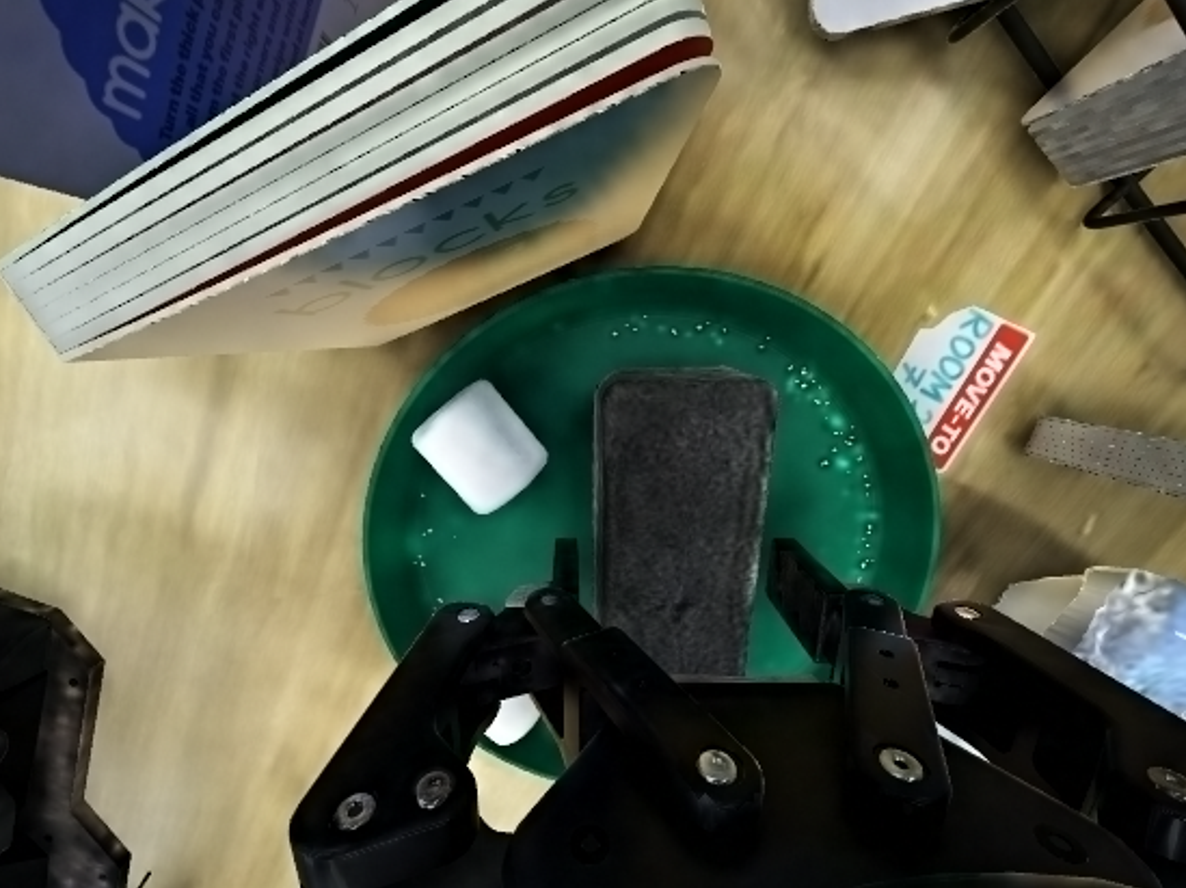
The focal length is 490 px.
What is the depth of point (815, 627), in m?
0.130
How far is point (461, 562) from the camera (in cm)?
17.6
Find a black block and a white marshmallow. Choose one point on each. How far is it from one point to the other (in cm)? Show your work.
Black block: at (649, 586), depth: about 14.6 cm
White marshmallow: at (467, 452), depth: about 13.5 cm
Difference across the image: about 6.5 cm
Depth difference = 14.6 - 13.5 = 1.1 cm
Total distance = sqrt(difference across the image^2 + depth difference^2) = sqrt(6.5^2 + 1.1^2) = 6.6 cm
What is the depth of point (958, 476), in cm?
17.2
